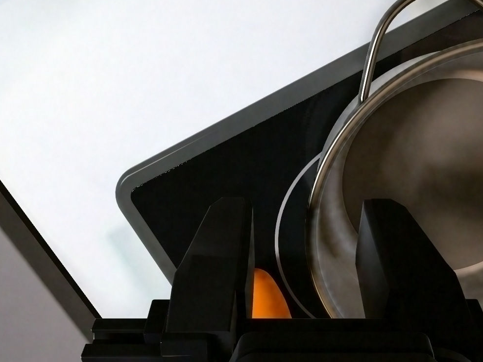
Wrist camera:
- What lateral offset separates the spot at (288, 79) from the gripper's fingertips?
- 0.4 centimeters left.
- What lateral offset separates the spot at (332, 5) from the gripper's fingertips?
- 1.3 centimeters right.
- I need the approach-axis distance from the fingertips to the spot at (332, 5).
(1) 3.9 centimeters
(2) 33.1 centimeters
(3) 16.2 centimeters
(4) 8.0 centimeters
- (4) 8.0 centimeters
